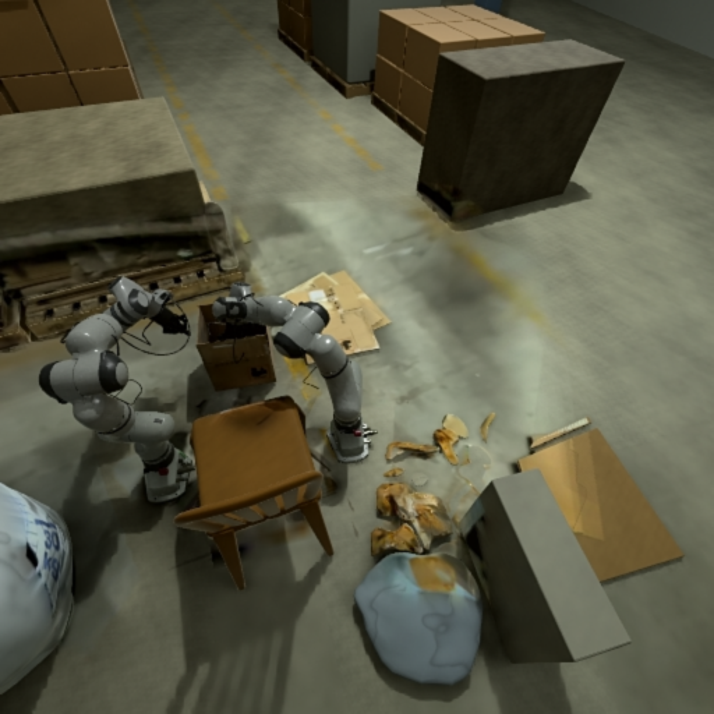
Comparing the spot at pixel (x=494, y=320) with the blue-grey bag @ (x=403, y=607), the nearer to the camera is the blue-grey bag @ (x=403, y=607).
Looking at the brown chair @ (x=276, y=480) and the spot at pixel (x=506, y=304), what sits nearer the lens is the brown chair @ (x=276, y=480).
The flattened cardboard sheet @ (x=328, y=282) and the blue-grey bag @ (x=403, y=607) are 1.73 metres apart.
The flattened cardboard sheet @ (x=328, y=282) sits 2.41 metres from the camera.
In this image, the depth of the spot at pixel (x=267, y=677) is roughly 1.25 metres.
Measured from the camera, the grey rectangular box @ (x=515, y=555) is 1.15 metres away.
